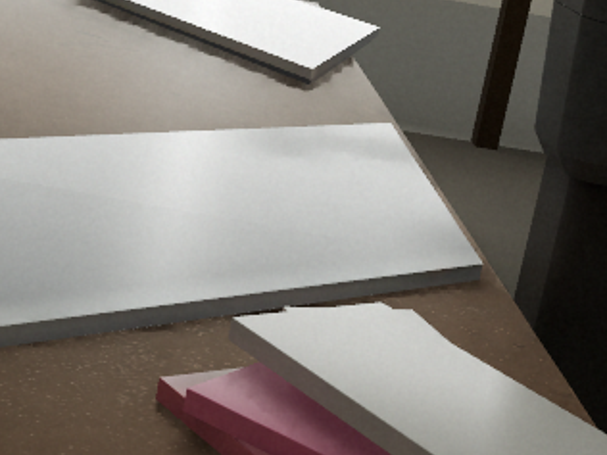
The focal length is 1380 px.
Query: How far does the spot at pixel column 75, row 154 lie from the point of view of this shot? No need to be exact. Tell me briefly.
Result: Roughly 1.4 m from the viewpoint.
Query: How far does the white panel seen at column 458, row 400 lie from the point of view of this shot? No need to be exact. Tell me briefly.
Result: Roughly 0.8 m from the viewpoint.
Query: How far does the spot at pixel column 500, row 398 lie from the point of view of this shot? No need to be exact. Tell me briefly.
Result: Roughly 0.8 m from the viewpoint.
Query: How far does the spot at pixel column 325, row 192 lie from the point of view of this shot? No need to be exact. Tell me briefly.
Result: Roughly 1.4 m from the viewpoint.
Query: How far does the spot at pixel column 41, row 160 lie from the point of view of this shot? No need to be exact. Tell me briefly.
Result: Roughly 1.3 m from the viewpoint.
Query: How far does the spot at pixel column 554, row 185 lie from the point of view of this shot? No need to be exact. Tell me briefly.
Result: Roughly 1.3 m from the viewpoint.
Query: Report the depth value at the spot at pixel column 586, row 267. No need to be exact. Tell me briefly.
Result: 1.2 m from the camera.
Query: Less than 1 m from the camera: is that where the spot at pixel column 444, row 394 is?
Result: yes
